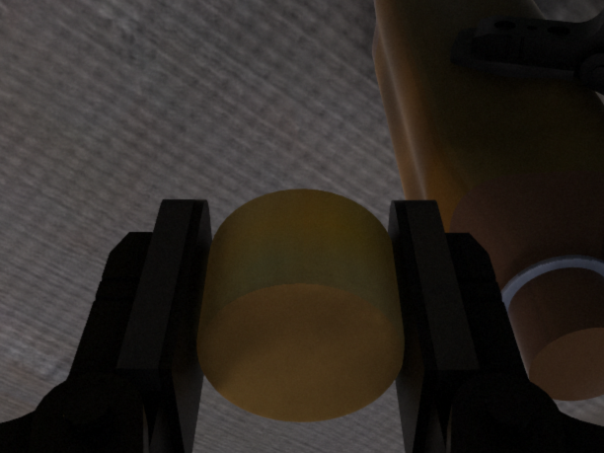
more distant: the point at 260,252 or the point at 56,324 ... The point at 56,324.
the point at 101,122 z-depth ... 37.0 cm.
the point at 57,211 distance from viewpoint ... 40.4 cm.
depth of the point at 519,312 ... 18.6 cm.
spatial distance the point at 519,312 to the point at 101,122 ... 24.9 cm.
